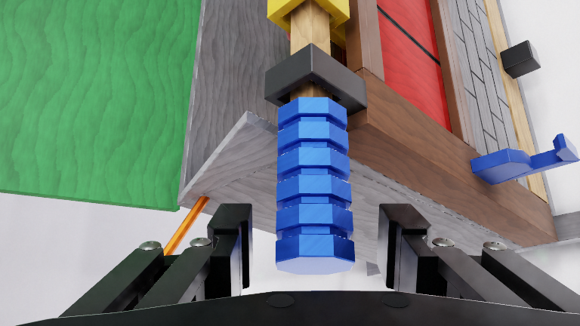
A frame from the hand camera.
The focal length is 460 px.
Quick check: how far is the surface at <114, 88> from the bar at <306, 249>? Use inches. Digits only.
5.8
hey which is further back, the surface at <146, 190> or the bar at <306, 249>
surface at <146, 190>
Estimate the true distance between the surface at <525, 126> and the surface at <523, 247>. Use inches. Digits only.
2.7
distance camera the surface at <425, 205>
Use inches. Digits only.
7.7
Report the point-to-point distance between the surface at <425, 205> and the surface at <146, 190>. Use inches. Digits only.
4.7
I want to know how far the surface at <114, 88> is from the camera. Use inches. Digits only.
8.3
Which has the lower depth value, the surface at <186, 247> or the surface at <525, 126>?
surface at <525, 126>
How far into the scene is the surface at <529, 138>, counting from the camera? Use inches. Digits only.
10.4
